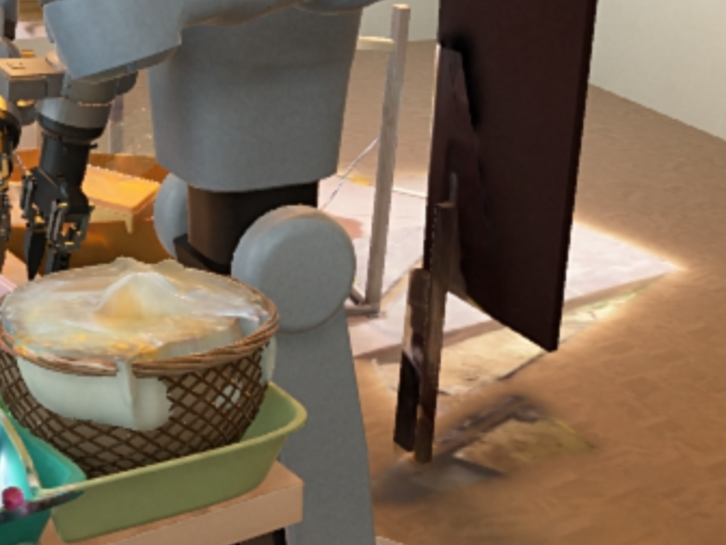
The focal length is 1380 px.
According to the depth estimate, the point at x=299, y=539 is 1.67 m from the camera.
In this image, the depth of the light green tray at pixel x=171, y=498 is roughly 1.26 m.
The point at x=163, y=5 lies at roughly 1.03 m from the camera.
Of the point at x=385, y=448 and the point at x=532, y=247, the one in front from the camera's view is the point at x=532, y=247.
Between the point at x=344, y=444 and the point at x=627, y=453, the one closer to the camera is the point at x=344, y=444.
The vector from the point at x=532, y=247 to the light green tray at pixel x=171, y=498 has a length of 1.32 m.
